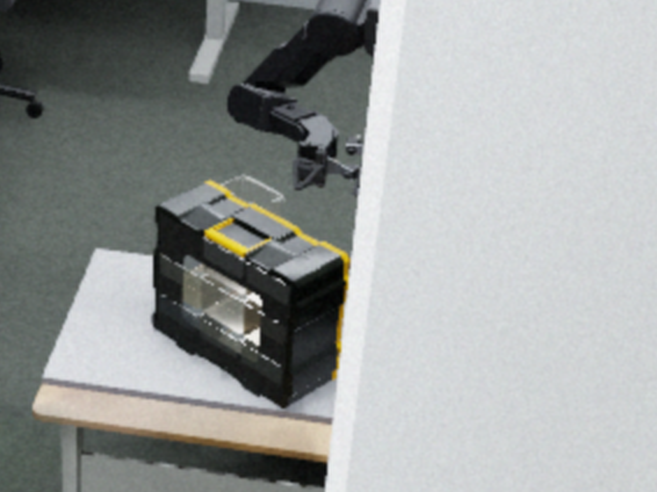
measured depth of the spot at pixel 84,384 (feet): 11
the spot at pixel 54,240 z-depth (feet): 16
the spot at pixel 319,314 depth estimate (feet): 10
measured depth of the spot at pixel 275,249 (feet): 10
the spot at pixel 68,242 camera depth (feet): 16
further back: the spot at pixel 535,107 or the spot at pixel 8,360: spot at pixel 8,360
